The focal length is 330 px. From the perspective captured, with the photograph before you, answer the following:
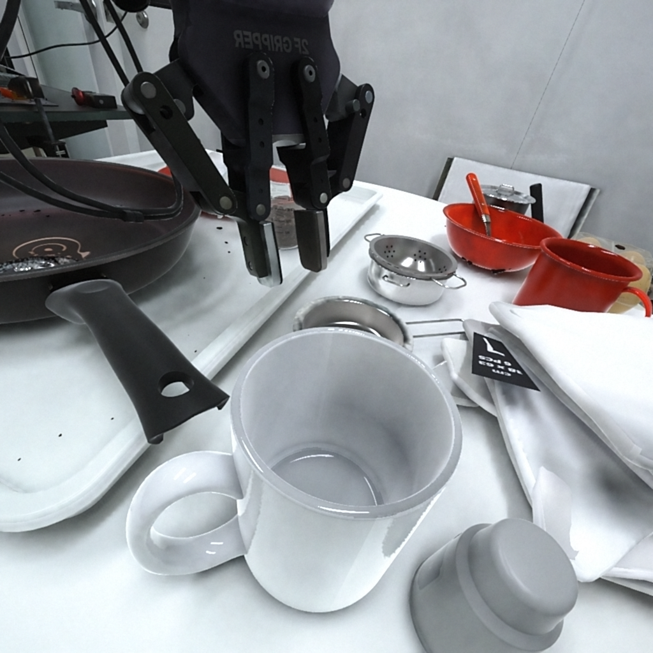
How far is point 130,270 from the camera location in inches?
10.67

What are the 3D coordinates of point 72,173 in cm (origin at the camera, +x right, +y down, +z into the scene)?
(-32.9, -19.9, 42.6)

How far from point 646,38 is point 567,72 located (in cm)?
15.9

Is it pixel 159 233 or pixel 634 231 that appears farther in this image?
pixel 634 231

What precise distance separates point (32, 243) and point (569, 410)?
1.672 feet

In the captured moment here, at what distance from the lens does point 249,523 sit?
120 mm

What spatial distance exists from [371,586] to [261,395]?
9.5cm

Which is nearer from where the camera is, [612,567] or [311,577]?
[311,577]

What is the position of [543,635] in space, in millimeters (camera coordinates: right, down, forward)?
(72, 102, 109)

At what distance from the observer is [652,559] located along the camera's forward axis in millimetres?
149

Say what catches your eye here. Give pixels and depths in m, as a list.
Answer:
- steel colander [439, 263]: 0.392 m
- metal cookware [513, 194]: 0.558 m
- white cup [324, 513]: 0.086 m

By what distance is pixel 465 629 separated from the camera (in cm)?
11.9

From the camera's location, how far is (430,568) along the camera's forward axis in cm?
14.5

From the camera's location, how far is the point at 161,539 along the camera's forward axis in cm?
13.0

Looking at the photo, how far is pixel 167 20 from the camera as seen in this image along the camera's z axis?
4.479 ft

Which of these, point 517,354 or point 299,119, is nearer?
point 299,119

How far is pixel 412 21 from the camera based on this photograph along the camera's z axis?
1.006 m

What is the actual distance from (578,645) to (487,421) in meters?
0.123
